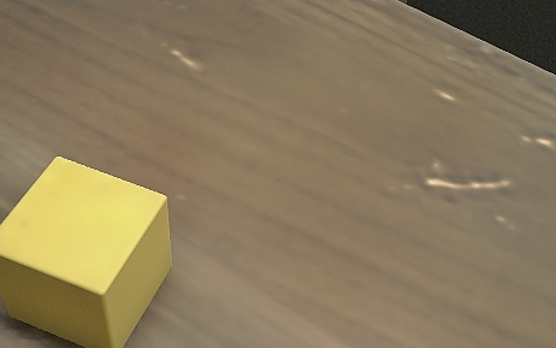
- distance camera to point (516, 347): 16.8 cm.
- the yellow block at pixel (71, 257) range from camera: 14.6 cm.
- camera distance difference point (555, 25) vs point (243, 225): 30.4 cm.
